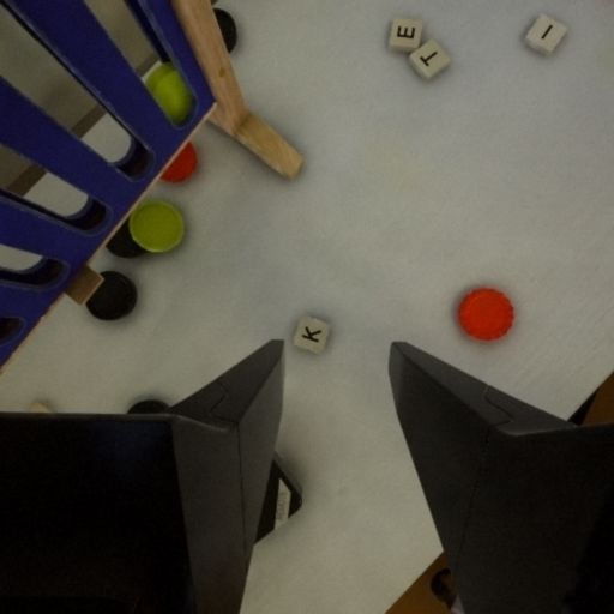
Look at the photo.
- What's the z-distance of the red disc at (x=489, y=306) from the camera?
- Around 0.227 metres.
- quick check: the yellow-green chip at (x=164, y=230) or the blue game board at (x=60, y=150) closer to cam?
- The blue game board.
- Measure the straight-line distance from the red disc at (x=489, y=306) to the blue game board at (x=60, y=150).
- Around 0.229 metres.
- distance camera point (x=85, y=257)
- Around 0.193 metres.
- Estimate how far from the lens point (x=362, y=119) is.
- Around 0.246 metres.
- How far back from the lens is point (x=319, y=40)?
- Around 0.253 metres.
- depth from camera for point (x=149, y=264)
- Around 0.248 metres.
